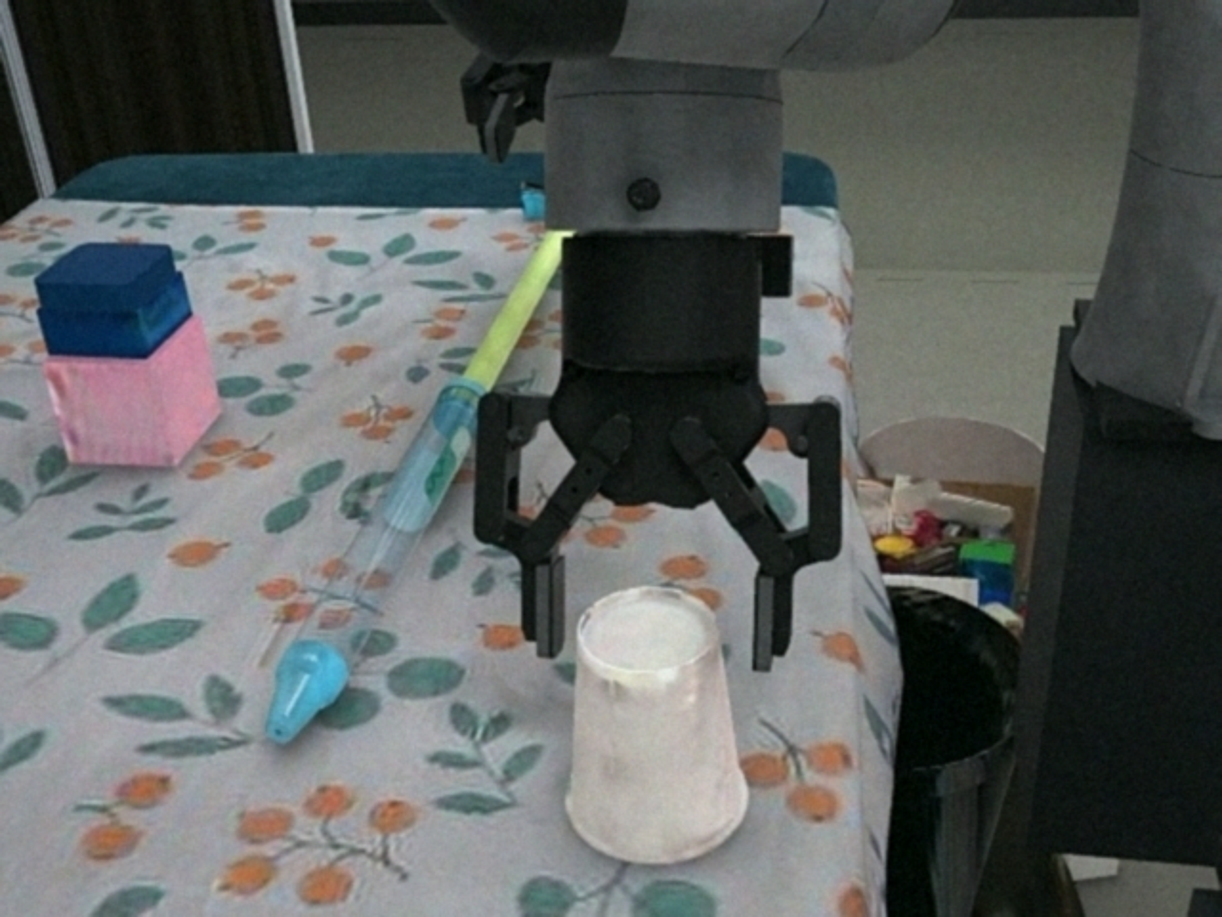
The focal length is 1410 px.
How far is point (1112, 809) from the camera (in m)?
0.98
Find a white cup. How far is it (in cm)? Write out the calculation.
Position in the image: (673, 753)
Endpoints: (656, 586), (656, 863)
Size in the image = 863 - 586 = 277 px
Actual size ≈ 10.8 cm
Distance from the camera = focal length · actual size / size in the image = 1410 · 10.8 / 277 = 55.0 cm
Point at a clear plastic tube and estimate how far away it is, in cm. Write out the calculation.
Position in the image: (348, 595)
Endpoints: (349, 546), (400, 573)
Size in the image = √((400 - 349)² + (573 - 546)²) = 58 px
Actual size ≈ 2.9 cm
Distance from the camera = focal length · actual size / size in the image = 1410 · 2.9 / 58 = 70.5 cm
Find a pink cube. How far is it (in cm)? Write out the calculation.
Position in the image: (113, 413)
Endpoints: (59, 425), (215, 381)
Size in the image = √((215 - 59)² + (425 - 381)²) = 162 px
Actual size ≈ 9.7 cm
Distance from the camera = focal length · actual size / size in the image = 1410 · 9.7 / 162 = 84.4 cm
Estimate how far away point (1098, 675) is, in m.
0.93
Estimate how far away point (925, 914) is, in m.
1.30
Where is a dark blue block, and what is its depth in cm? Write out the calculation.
Position in the image: (77, 295)
Endpoints: (40, 300), (189, 300)
Size in the image = 189 - 40 = 149 px
Actual size ≈ 8.6 cm
Distance from the camera = focal length · actual size / size in the image = 1410 · 8.6 / 149 = 81.4 cm
